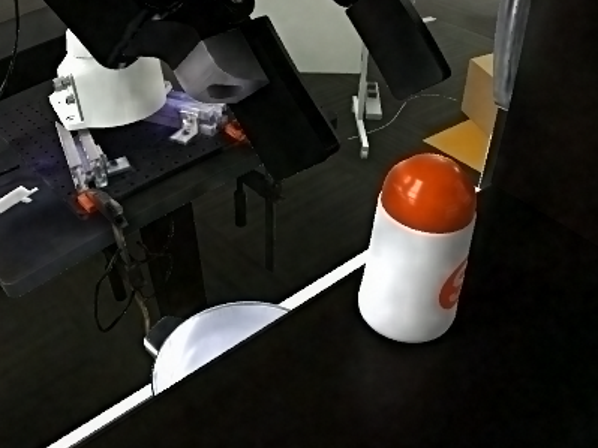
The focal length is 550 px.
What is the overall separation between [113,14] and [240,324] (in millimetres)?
315

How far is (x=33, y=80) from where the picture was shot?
42.92 inches

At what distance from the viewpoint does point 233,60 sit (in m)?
0.121

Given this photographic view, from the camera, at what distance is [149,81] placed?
2.535 ft

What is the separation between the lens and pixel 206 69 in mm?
121

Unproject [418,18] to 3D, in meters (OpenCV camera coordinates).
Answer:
(0.038, -0.067, 0.168)

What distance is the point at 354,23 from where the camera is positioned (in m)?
0.178

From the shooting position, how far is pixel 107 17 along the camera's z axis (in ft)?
0.361

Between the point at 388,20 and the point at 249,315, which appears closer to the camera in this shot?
the point at 388,20

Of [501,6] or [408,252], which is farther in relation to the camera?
[501,6]

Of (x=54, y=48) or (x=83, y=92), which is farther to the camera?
(x=54, y=48)

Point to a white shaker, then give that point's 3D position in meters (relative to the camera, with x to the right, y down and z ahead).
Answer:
[400, 276], at (0.030, 0.015, 0.160)

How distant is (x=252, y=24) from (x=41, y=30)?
125.6cm

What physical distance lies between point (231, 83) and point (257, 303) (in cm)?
28.2

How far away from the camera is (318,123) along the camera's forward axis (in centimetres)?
12.8

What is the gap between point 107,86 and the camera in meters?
0.733

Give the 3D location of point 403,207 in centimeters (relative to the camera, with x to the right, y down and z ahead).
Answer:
(2.9, -0.5, 14.9)

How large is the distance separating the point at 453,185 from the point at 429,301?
0.126ft
